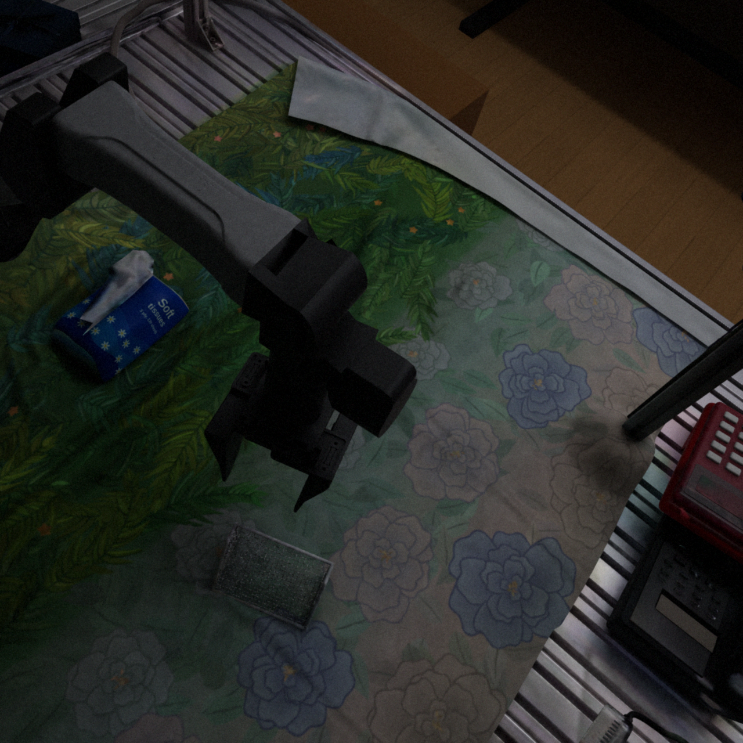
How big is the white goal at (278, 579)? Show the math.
Actual size ≈ 11.1 cm
Edge pixels: (220, 555), (320, 597)
Size in the image = √((320 − 220)² + (597 − 555)²) = 108 px
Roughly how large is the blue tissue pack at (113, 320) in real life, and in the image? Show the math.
Actual size ≈ 14.1 cm
Edge pixels: (71, 358), (160, 280)
Size in the image = √((160 − 71)² + (358 − 280)²) = 118 px
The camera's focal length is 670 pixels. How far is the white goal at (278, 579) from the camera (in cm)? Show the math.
Distance = focal length × actual size ÷ size in the image = 670 × 11.1 ÷ 108 = 68.9 cm
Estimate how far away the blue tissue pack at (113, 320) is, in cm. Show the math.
Distance = focal length × actual size ÷ size in the image = 670 × 14.1 ÷ 118 = 80.1 cm
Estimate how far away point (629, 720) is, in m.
0.558
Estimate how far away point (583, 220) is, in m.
1.082
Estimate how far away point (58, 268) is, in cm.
82.6
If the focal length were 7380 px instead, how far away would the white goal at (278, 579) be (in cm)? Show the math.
Distance = focal length × actual size ÷ size in the image = 7380 × 11.1 ÷ 108 = 758.5 cm
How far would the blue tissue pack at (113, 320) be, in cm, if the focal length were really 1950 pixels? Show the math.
Distance = focal length × actual size ÷ size in the image = 1950 × 14.1 ÷ 118 = 233.0 cm
